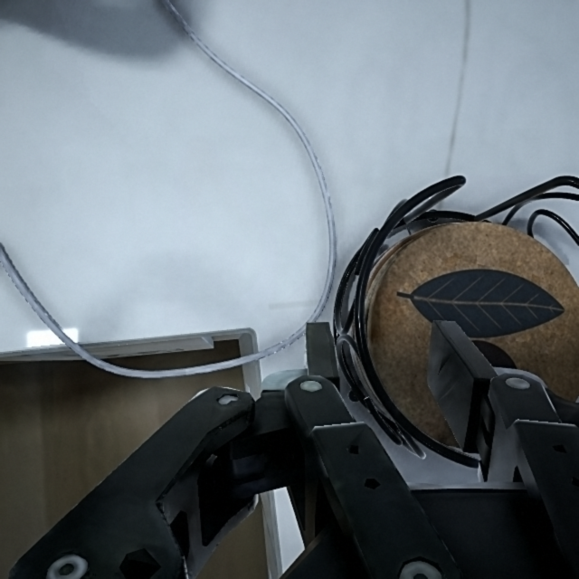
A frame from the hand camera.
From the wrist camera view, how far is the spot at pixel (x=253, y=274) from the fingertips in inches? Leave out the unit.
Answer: 4.5
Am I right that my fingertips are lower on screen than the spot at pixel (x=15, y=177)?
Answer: yes
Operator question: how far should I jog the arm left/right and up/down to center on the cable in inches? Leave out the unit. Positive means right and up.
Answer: [-0.1, +0.0]
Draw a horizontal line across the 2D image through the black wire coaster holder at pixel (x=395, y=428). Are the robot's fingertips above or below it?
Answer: above
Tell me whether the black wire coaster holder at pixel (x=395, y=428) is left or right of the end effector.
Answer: right
